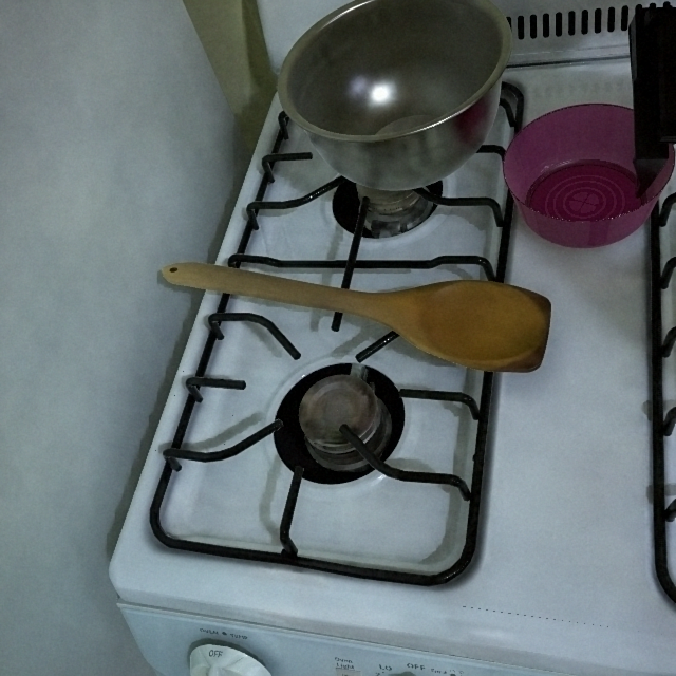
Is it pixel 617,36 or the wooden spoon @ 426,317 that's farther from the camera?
pixel 617,36
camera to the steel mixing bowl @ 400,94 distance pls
0.658 meters
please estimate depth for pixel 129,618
0.532 meters
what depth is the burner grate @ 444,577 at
0.456 meters
